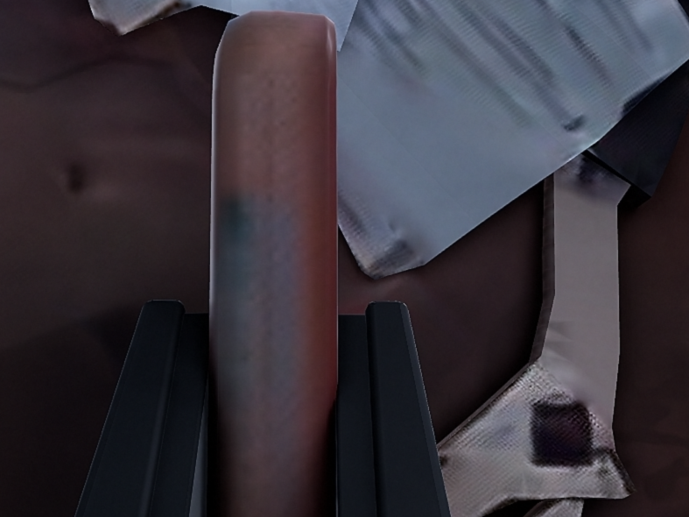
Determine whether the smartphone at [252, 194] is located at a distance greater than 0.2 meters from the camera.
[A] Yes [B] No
[B] No

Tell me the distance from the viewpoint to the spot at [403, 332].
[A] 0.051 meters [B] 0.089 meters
[B] 0.089 meters

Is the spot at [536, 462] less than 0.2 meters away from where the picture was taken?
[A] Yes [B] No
[B] No

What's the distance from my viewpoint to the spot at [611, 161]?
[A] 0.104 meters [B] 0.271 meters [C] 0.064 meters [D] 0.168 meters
[B] 0.271 meters

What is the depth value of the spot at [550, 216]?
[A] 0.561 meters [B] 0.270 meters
[B] 0.270 meters

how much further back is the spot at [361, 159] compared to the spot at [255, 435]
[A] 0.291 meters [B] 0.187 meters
[B] 0.187 meters

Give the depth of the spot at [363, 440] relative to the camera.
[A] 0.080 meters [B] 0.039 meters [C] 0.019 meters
[A] 0.080 meters

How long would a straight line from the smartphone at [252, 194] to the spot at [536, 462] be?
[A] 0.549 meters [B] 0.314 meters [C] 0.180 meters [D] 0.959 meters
[C] 0.180 meters

